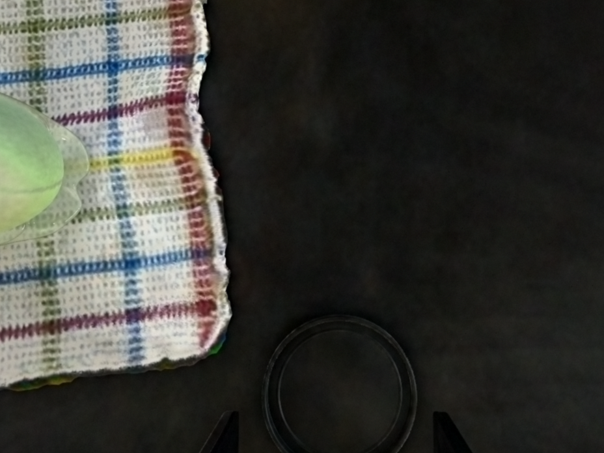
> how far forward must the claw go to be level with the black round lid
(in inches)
0.5 inches.
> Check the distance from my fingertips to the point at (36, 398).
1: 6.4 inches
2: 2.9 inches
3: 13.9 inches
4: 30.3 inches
1
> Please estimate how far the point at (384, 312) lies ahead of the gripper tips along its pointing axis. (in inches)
0.6 inches.
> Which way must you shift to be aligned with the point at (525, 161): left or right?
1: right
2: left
1
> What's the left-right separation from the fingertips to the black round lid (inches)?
Left 0.1 inches.
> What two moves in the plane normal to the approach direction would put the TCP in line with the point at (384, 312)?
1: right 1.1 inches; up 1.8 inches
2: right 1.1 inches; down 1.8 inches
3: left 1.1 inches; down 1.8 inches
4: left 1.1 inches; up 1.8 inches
1
